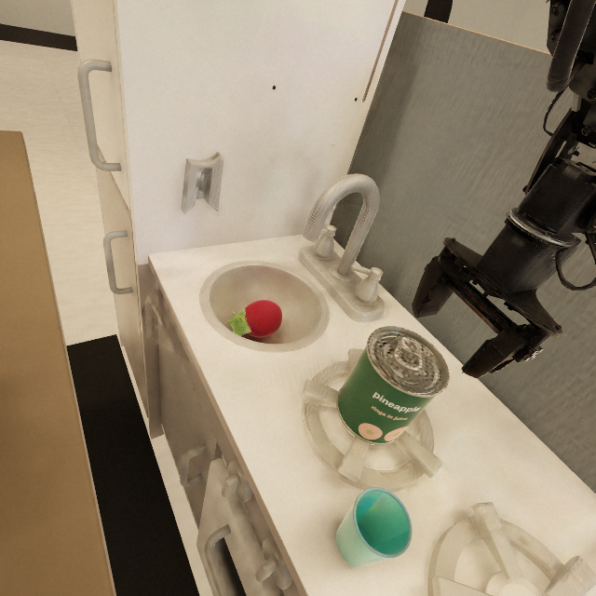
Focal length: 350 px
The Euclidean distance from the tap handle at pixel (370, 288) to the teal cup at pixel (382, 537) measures 26.7 centimeters.
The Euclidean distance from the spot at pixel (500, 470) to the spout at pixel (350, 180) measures 32.3 centimeters.
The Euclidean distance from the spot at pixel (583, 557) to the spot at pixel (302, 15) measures 56.4 centimeters.
